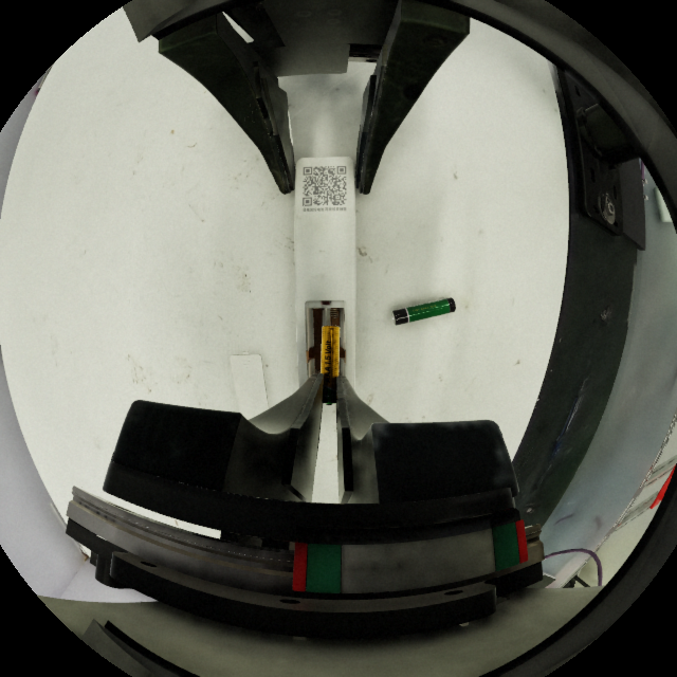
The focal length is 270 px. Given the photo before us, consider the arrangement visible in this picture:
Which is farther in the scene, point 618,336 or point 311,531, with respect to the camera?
point 618,336

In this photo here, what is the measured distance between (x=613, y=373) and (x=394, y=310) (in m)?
0.277

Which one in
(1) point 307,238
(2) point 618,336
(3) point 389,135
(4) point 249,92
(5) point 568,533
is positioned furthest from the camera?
(5) point 568,533

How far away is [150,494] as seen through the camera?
0.025 m

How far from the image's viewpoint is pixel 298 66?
93mm

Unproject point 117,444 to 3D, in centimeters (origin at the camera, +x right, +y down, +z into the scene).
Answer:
(-3.4, 1.6, 3.0)

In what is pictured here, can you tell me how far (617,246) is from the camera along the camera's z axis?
0.534ft

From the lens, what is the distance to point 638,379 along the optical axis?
0.200 metres

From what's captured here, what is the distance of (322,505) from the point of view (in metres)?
0.027

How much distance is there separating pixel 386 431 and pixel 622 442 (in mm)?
473

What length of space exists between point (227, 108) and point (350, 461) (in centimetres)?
14.0

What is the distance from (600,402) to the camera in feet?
0.656

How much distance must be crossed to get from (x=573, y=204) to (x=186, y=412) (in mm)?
292

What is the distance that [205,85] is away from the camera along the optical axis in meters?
0.062

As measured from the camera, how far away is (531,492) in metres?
0.225

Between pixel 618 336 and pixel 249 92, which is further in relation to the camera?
pixel 618 336

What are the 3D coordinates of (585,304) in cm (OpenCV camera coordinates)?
(22.8, -3.2, 17.8)
